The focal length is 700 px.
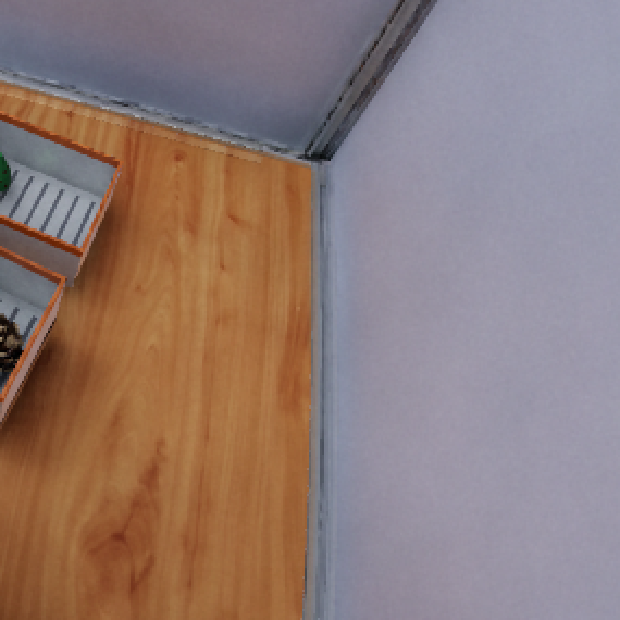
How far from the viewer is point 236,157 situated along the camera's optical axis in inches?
29.23

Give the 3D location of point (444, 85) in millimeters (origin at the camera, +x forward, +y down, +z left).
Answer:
(580, -189, -121)

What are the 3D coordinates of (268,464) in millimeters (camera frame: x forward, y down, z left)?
(594, 133, 33)

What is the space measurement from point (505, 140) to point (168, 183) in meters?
0.352

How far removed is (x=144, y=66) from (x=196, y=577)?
0.527m

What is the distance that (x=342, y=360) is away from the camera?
670 mm

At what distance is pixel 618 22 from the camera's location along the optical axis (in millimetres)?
376

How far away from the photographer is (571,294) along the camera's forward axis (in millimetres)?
392

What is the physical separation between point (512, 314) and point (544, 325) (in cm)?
3.5

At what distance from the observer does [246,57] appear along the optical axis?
0.711 meters

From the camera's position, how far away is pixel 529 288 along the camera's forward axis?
430 millimetres

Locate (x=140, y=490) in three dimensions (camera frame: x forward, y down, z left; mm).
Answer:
(535, 147, 129)

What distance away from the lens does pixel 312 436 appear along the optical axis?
0.630 meters

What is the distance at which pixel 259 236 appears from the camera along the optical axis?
2.314 ft

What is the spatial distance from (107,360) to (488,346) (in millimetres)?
309

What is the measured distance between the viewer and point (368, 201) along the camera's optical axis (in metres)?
0.689
